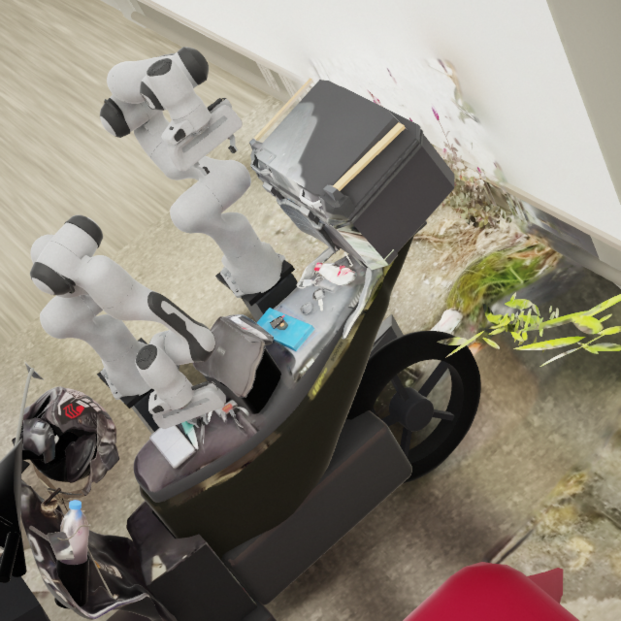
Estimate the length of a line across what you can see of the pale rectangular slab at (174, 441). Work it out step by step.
Real size ≈ 7.5 cm
Opposite edges: (161, 453), (183, 435)
Apparent size = √((183 - 161)² + (453 - 435)²) = 28 px
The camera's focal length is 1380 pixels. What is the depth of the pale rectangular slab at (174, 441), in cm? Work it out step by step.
Distance = focal length · real size / apparent size = 1380 · 7.5 / 28 = 369.6 cm
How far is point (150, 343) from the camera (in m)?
3.608
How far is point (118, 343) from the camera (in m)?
3.824
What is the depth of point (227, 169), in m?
3.826
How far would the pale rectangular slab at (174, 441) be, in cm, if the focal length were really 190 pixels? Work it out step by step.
Distance = focal length · real size / apparent size = 190 · 7.5 / 28 = 50.9 cm
